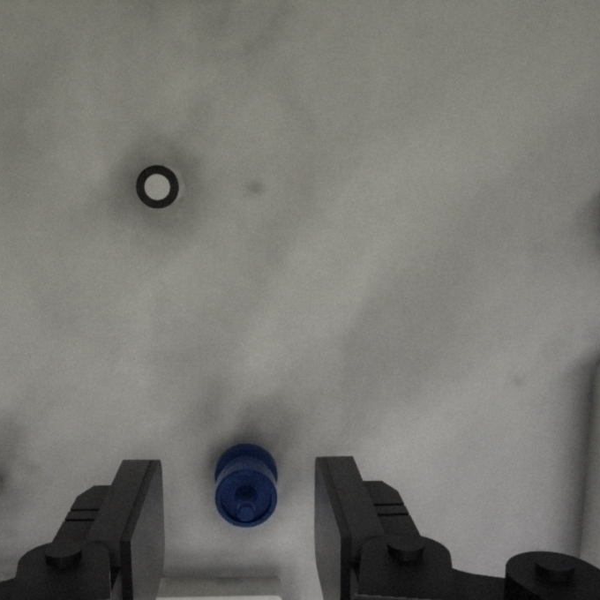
Edge to edge, the small blue cylinder spans twelve millimetres.
The object referred to as the small blue cylinder is roughly eighteen millimetres long.
In this image, the depth of the small blue cylinder is roughly one hundred sixty-six millimetres.
